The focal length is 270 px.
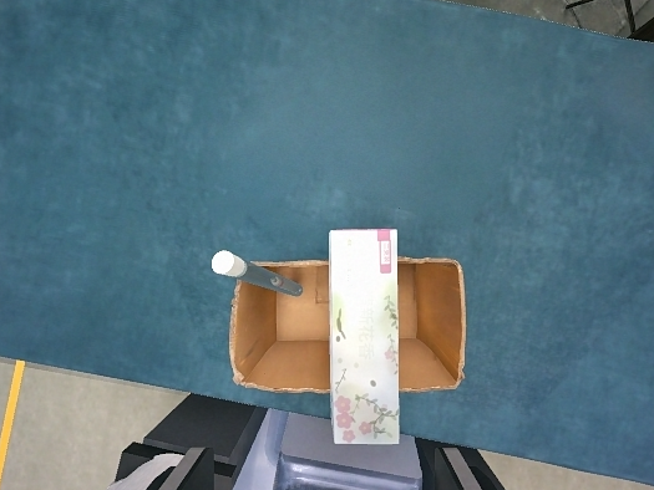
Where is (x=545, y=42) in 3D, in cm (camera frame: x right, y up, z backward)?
(36.3, 33.5, -43.6)

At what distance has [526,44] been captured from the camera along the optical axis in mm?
437

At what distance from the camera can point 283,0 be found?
18.03 inches

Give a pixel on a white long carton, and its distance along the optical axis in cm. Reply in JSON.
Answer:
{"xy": [353, 301], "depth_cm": 23.9}

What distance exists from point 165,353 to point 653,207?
0.83 m

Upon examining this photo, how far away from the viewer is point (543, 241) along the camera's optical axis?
1.401 ft

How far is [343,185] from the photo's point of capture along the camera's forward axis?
445 mm

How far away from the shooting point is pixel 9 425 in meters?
1.24

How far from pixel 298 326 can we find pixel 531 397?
0.39m

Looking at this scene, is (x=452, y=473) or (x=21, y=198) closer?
(x=452, y=473)

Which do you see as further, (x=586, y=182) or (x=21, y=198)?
(x=21, y=198)

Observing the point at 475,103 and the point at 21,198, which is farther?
the point at 21,198

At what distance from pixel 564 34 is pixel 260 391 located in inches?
30.30

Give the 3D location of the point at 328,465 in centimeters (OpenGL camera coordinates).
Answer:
(0.5, -39.7, -48.8)

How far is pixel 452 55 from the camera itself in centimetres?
44.2

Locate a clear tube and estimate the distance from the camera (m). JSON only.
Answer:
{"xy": [270, 277], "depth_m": 0.306}

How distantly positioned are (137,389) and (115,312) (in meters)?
1.03

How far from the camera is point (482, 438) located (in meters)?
0.42

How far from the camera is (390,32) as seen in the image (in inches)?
17.65
